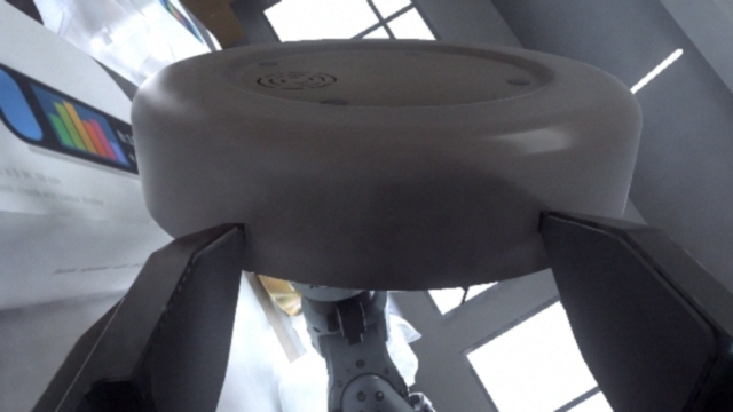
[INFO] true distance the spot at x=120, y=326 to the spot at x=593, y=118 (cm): 11
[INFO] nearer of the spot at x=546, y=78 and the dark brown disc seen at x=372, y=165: dark brown disc seen at x=372, y=165
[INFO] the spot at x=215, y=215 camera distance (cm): 11
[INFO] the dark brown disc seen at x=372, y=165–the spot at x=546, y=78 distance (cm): 9
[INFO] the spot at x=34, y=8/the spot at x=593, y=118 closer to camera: spot at x=593, y=118
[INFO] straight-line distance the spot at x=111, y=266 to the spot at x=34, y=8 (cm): 30
